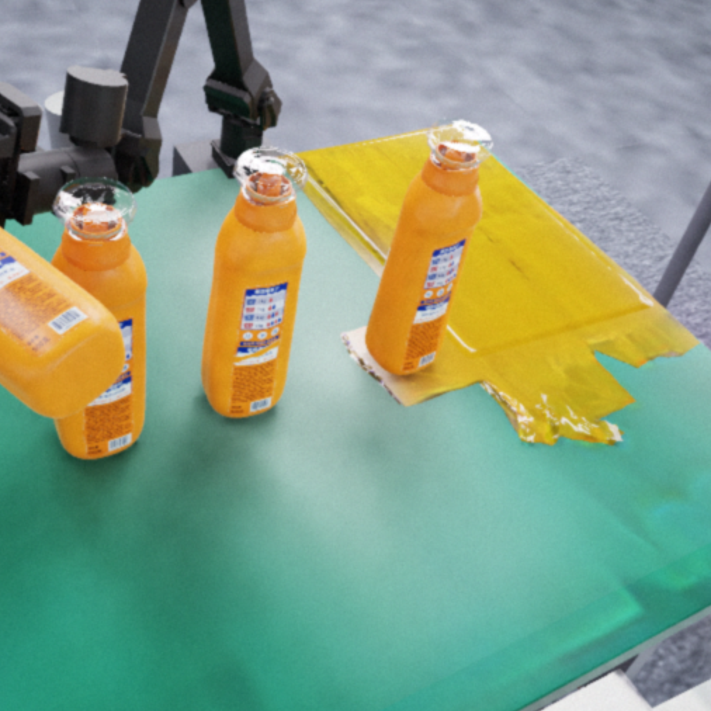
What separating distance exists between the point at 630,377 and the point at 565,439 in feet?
0.482

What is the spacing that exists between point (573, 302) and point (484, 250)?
0.137m

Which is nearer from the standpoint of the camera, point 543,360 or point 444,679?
point 444,679

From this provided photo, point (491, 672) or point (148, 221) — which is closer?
point (491, 672)

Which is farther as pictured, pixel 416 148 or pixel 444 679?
pixel 416 148

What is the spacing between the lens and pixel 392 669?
2.717 feet

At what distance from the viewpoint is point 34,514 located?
2.852 feet

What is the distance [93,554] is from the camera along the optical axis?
85.2 centimetres

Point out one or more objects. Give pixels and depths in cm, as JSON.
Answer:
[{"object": "yellow sheet", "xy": [529, 340], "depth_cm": 115.9}, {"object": "orange bottle", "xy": [41, 329], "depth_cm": 64.1}]

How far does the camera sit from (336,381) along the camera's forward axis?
41.58 inches

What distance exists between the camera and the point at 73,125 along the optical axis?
34.24 inches

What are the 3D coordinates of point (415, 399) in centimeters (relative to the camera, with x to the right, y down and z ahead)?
(6.5, 4.8, 105.7)

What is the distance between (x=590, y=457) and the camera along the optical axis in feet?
3.423

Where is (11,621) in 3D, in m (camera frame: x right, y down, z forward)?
(-0.286, 0.222, 0.795)

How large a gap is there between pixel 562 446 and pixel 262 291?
387 mm

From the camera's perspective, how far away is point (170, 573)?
0.853 meters

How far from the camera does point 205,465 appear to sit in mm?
943

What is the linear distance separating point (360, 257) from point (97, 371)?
59.9cm
